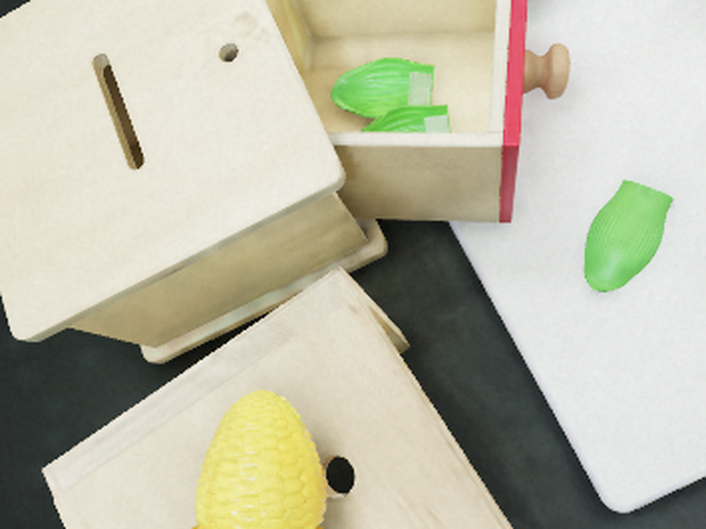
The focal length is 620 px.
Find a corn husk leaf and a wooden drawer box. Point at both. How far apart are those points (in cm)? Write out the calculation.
Corn husk leaf: pixel (633, 241), depth ≈ 29.8 cm
Wooden drawer box: pixel (191, 88), depth ≈ 25.7 cm
Difference in the image plane ≈ 20.9 cm
Depth difference = 29.8 − 25.7 = 4.1 cm
Straight-line distance = √(difference in the image plane² + depth difference²) = √(20.9² + 4.1²) = 21.3 cm
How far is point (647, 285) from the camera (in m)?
0.301
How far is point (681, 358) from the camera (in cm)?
29.2
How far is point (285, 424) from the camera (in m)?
0.172
